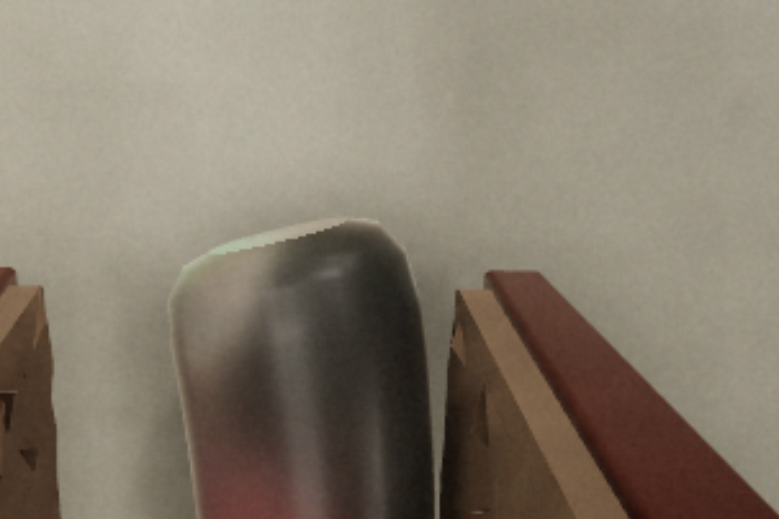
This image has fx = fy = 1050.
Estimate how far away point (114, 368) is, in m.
0.091
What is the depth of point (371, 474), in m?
0.061
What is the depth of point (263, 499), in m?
0.062
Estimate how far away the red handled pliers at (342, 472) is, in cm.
6.5
